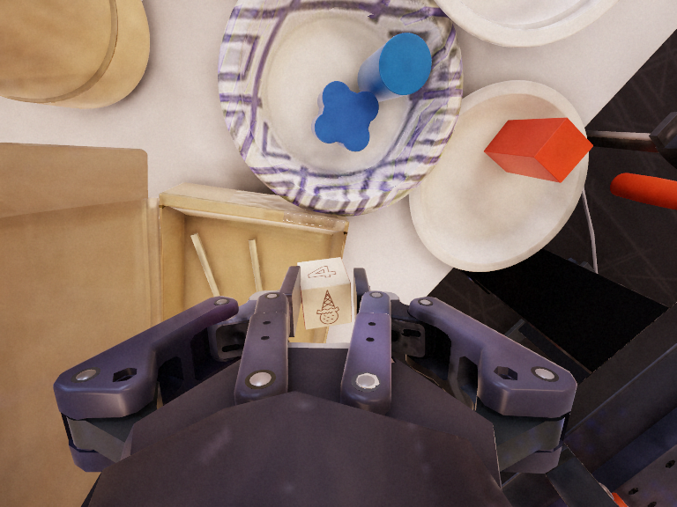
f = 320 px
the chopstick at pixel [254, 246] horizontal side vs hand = left
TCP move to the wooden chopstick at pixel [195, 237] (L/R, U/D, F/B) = left 10.4 cm, up 0.9 cm and forward 7.6 cm
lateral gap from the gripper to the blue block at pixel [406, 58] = right 4.2 cm
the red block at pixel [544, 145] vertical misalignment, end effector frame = up 7.5 cm
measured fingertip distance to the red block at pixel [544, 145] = 16.2 cm
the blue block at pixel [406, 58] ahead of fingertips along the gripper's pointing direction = 3.0 cm
